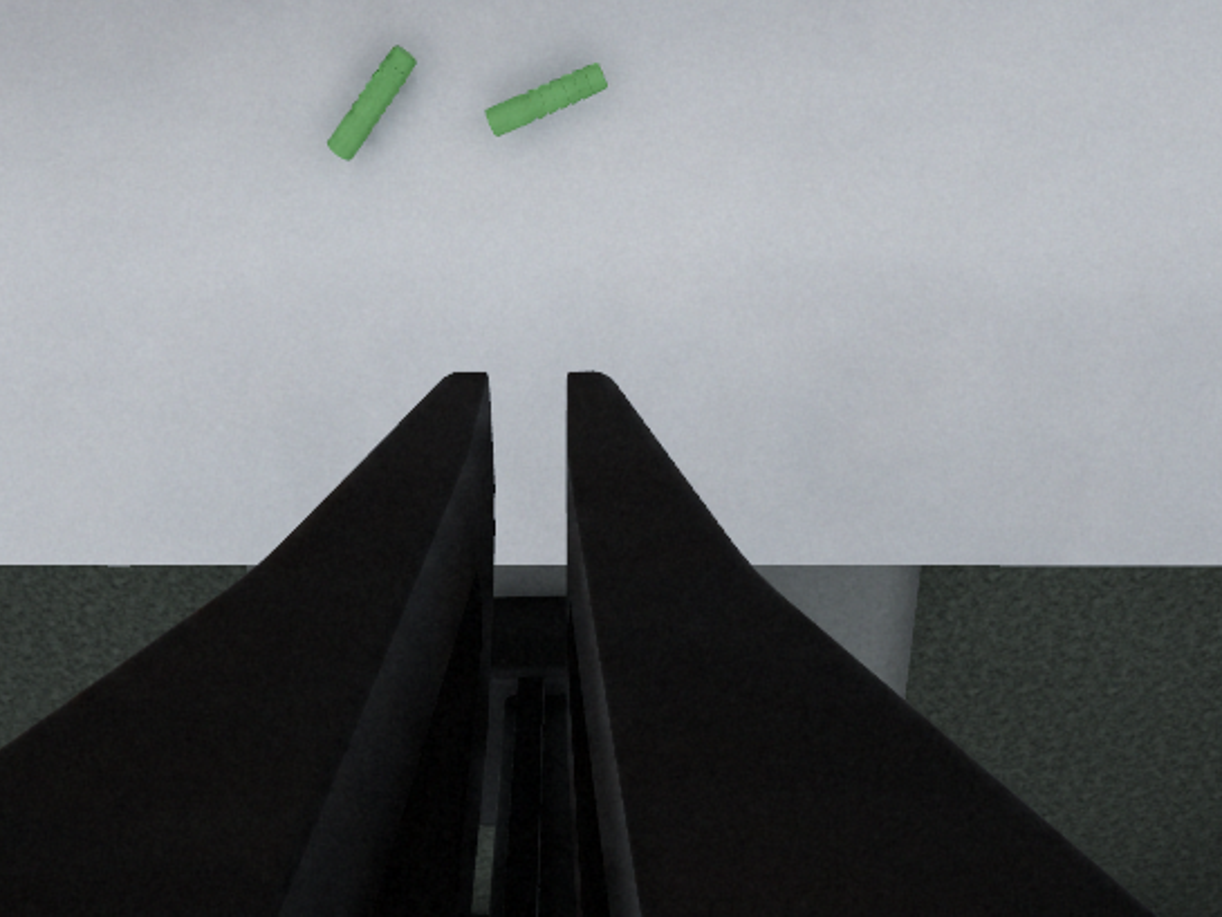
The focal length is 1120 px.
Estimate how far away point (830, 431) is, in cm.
25.6
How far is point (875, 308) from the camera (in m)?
0.244
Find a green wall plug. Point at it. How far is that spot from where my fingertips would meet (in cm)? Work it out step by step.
Where the fingertips would meet: at (529, 437), depth: about 8.6 cm
Green wall plug: at (366, 102), depth: about 21.9 cm
Forward = object depth - fingertip depth = 21.9 - 8.6 = 13.3 cm
Right of the fingertips: about -3.7 cm
Down from the fingertips: about -5.9 cm
Total distance = sqrt(forward^2 + right^2 + down^2) = sqrt(13.3^2 + (-3.7)^2 + (-5.9)^2) = 15.0 cm
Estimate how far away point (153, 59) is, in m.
0.222
